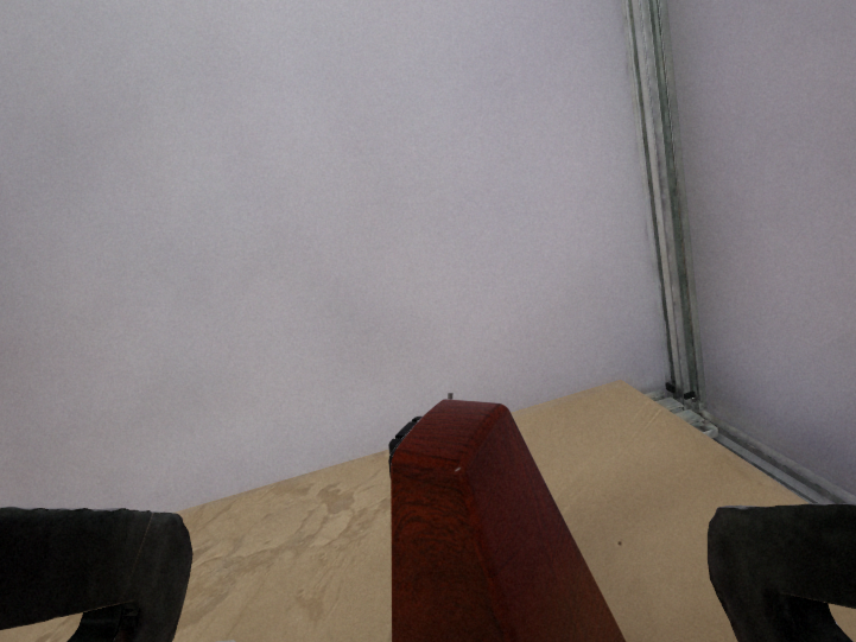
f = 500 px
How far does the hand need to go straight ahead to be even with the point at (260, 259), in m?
0.397 m
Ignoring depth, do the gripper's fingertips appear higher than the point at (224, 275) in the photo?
no
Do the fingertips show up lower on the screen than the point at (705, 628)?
no
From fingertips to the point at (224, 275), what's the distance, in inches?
17.4 in
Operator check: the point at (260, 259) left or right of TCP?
left
